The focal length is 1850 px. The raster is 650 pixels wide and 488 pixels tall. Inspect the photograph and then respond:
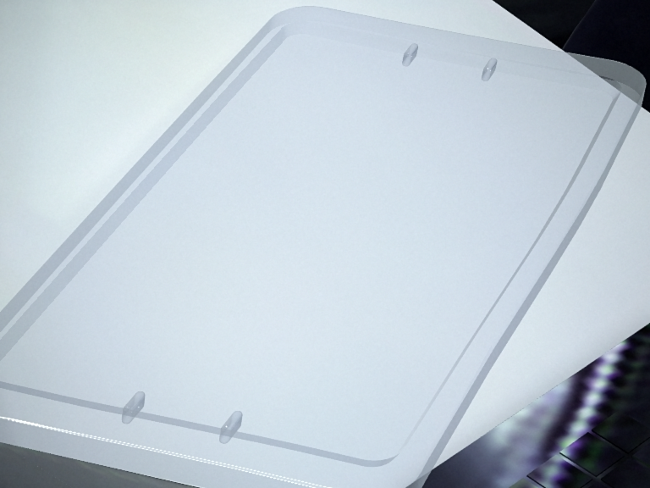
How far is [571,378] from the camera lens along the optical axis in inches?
27.67

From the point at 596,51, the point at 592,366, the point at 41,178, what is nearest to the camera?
the point at 592,366

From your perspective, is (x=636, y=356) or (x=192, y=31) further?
(x=192, y=31)

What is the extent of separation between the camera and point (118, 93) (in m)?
0.88

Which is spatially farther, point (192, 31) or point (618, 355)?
point (192, 31)

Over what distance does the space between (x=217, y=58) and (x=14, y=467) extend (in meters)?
0.45

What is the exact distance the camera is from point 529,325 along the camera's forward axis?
2.448 ft

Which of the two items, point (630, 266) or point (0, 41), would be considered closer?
point (630, 266)

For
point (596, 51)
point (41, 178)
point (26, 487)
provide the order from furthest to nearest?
point (596, 51) > point (41, 178) > point (26, 487)

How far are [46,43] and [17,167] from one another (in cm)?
11.1

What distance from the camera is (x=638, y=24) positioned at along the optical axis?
2.23 m

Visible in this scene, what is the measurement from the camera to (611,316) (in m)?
0.75

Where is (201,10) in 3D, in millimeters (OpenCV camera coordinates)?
(-63, -120, 949)

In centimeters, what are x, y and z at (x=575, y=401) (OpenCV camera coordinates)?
(9.4, 5.9, 69.2)

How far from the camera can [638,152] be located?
85.5cm

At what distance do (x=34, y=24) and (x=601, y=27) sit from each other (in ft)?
4.68

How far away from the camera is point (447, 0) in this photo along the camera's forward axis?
96.8 centimetres

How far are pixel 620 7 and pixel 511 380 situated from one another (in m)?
1.62

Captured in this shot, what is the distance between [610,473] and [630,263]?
5.83 inches

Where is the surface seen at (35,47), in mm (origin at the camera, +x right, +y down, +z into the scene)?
(-143, -97, 913)

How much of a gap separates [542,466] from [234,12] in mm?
372

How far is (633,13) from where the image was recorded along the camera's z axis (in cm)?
224.5

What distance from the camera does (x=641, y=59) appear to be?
7.245 feet
